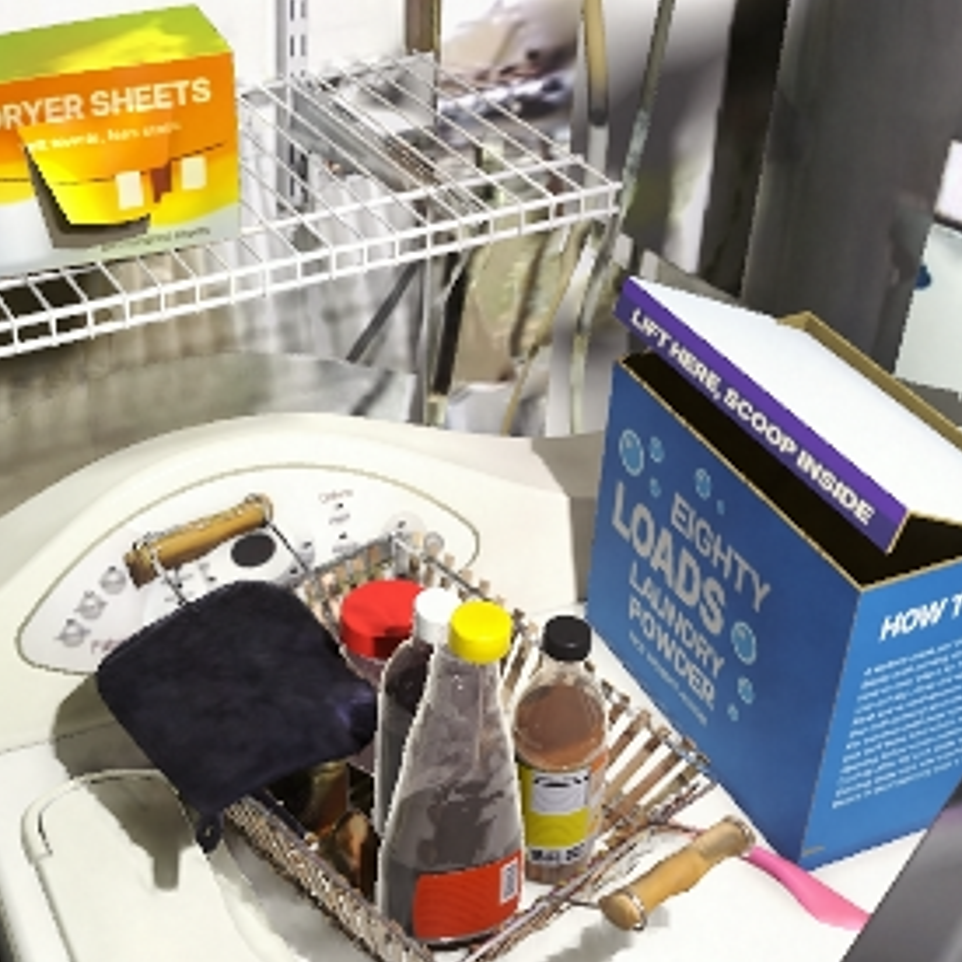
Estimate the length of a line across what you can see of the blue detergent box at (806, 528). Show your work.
Actual size ≈ 28.6 cm
Edge pixels: (661, 716), (913, 392)
Apparent size = √((913 − 661)² + (716 − 392)²) = 410 px
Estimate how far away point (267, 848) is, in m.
1.16
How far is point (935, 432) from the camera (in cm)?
118.5
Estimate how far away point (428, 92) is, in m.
1.58
